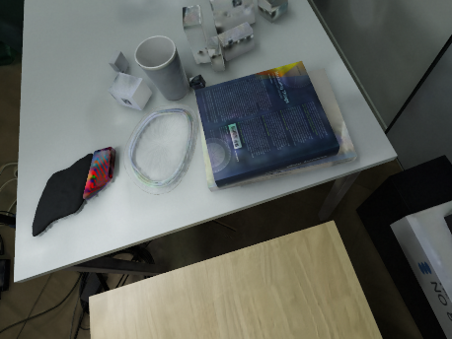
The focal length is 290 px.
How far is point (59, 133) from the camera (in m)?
0.69
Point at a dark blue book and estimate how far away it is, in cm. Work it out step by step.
Location: (273, 118)
Edge pixels: (205, 139), (322, 106)
Size in pixels = √((322 − 205)² + (139 − 106)²) = 122 px
True size ≈ 23.9 cm
Depth = focal length × true size ÷ size in pixels = 290 × 23.9 ÷ 122 = 56.8 cm
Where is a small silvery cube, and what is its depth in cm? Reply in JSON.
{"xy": [267, 5], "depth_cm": 73.7}
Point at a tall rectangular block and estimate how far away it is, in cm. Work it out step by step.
Location: (197, 30)
Edge pixels: (188, 6), (205, 62)
Size in pixels = √((205 − 188)² + (62 − 6)²) = 59 px
True size ≈ 13.2 cm
Depth = focal length × true size ÷ size in pixels = 290 × 13.2 ÷ 59 = 64.9 cm
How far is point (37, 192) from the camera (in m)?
0.64
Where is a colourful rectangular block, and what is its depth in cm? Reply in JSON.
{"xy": [95, 168], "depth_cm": 62.1}
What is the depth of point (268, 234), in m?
1.26
